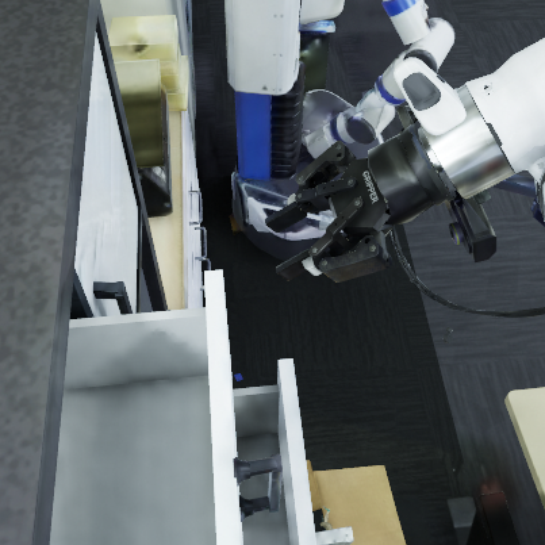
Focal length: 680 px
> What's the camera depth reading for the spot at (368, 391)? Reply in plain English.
The spot at (368, 391) is at a depth of 2.19m.
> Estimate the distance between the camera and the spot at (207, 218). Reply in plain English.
The distance from the camera to the spot at (207, 218) is 2.60m.
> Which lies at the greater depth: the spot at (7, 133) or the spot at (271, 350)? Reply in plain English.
Of the spot at (7, 133) and the spot at (271, 350), the one farther from the camera is the spot at (271, 350).
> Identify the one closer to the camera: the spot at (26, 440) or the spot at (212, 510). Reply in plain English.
Of the spot at (26, 440) and the spot at (212, 510), the camera is closer to the spot at (26, 440).
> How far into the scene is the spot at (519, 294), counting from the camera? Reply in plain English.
The estimated depth of the spot at (519, 294) from the camera is 2.40m.
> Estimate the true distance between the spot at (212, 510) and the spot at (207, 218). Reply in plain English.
Straight-line distance, the spot at (212, 510) to the spot at (207, 218): 2.06m.
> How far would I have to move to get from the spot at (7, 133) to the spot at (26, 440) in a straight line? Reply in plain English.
The distance from the spot at (7, 133) to the spot at (26, 440) is 0.28m.
